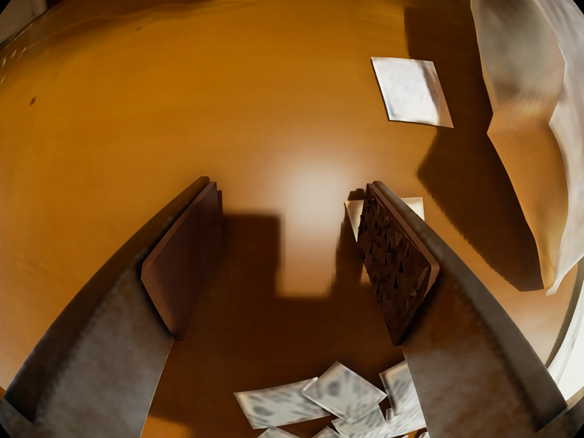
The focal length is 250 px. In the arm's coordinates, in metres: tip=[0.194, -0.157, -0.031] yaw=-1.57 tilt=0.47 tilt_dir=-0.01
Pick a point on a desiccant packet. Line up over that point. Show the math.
Desiccant packet: pixel (416, 86)
Going straight down, the gripper lands at: (289, 213)
Error right in the image ≈ 0.058 m
Error up in the image ≈ 0.063 m
Image right, in the arm's axes = (cos(yaw), sin(yaw)) = (cos(-1.57), sin(-1.57)) = (0.001, -1.000)
Image up, in the arm's axes = (-sin(yaw), cos(yaw)) = (1.000, 0.001)
Move = error right × image right + error up × image up = 0.058 × (0.001, -1.000) + 0.063 × (1.000, 0.001) = (0.063, -0.058) m
Goal = tip + move = (0.194, -0.157) + (0.063, -0.058) = (0.257, -0.215) m
Length of the move = √(0.063² + (-0.058)²) = 0.086 m
Lined up already (within 0.02 m)? 0.086 ≥ 0.02, so no
